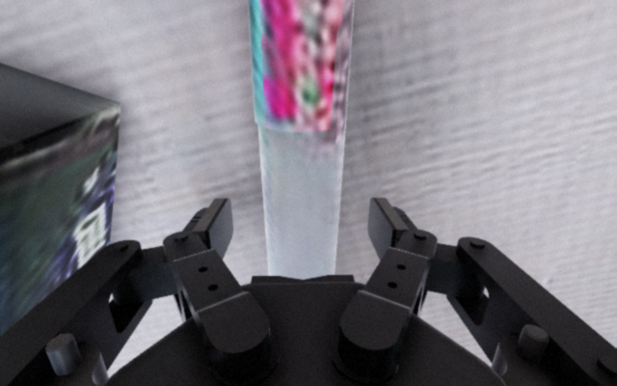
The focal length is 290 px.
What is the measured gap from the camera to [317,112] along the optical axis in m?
0.114

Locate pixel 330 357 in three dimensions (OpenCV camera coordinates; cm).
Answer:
(0.5, 3.5, 6.3)

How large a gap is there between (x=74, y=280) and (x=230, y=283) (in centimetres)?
4.8

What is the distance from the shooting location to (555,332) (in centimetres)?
6.8

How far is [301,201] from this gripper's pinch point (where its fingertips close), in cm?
2.3

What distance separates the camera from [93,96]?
0.465 feet

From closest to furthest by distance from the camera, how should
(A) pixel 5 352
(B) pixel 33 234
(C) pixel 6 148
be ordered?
(A) pixel 5 352, (C) pixel 6 148, (B) pixel 33 234

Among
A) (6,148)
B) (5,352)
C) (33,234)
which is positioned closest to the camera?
(5,352)

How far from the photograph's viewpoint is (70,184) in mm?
125

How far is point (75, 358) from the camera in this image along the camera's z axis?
6.7 cm

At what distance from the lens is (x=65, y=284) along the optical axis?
0.271 ft

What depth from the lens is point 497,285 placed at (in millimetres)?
84

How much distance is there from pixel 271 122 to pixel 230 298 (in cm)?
7.3

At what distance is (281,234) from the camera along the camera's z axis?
0.145 m

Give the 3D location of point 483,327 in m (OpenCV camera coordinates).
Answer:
(0.054, 0.042, 0.091)

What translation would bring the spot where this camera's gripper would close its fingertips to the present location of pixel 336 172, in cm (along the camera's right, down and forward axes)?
(1.7, -2.0, -2.0)

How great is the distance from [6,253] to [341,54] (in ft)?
0.451

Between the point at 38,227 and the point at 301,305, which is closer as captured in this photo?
the point at 301,305

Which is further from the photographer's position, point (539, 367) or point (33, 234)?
point (33, 234)

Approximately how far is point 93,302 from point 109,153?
98mm

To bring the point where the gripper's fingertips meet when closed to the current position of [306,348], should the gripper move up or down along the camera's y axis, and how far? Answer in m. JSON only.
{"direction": "down", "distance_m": 0.023}

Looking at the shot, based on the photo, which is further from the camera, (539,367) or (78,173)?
(78,173)

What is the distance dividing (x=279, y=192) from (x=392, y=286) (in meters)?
0.071

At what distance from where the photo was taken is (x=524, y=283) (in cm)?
8.5

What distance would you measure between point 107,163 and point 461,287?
172mm

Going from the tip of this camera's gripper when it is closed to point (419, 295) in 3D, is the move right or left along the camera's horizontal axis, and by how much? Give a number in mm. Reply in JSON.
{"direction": "right", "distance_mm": 37}

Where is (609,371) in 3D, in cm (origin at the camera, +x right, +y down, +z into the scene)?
(6.0, 3.5, 5.8)
